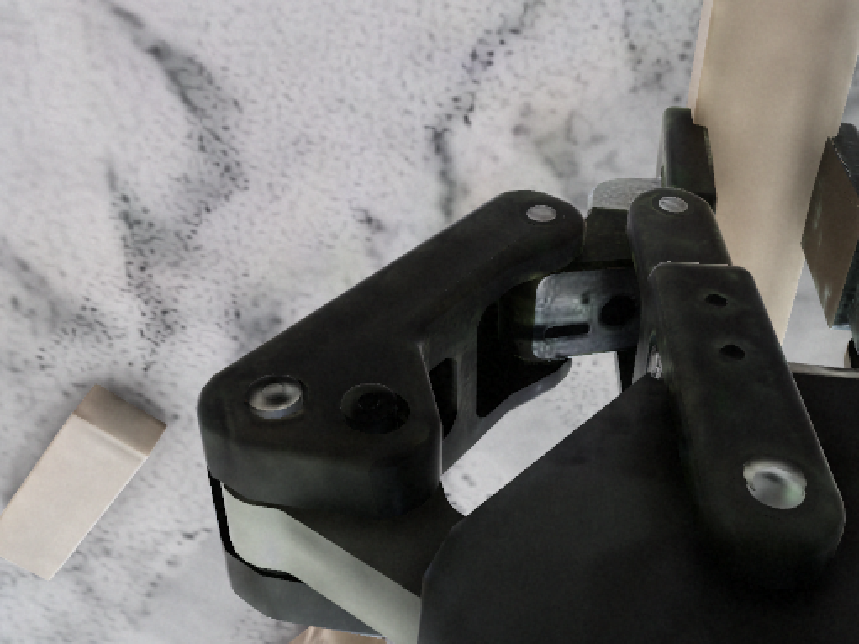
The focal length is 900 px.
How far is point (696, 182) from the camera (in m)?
0.14
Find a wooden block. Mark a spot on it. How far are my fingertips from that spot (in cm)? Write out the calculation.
Where the fingertips would meet: at (747, 161), depth ≈ 17.0 cm
Wooden block: at (26, 538), depth ≈ 29.2 cm
Ahead = object depth - fingertip depth = 29.2 - 17.0 = 12.2 cm
Right of the fingertips ≈ -20.6 cm
Down from the fingertips ≈ 10.8 cm
Distance = √(ahead² + right² + down²) = √(12.2² + (-20.6)² + 10.8²) = 26.3 cm
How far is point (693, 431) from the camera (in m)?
0.08
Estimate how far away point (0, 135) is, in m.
0.24
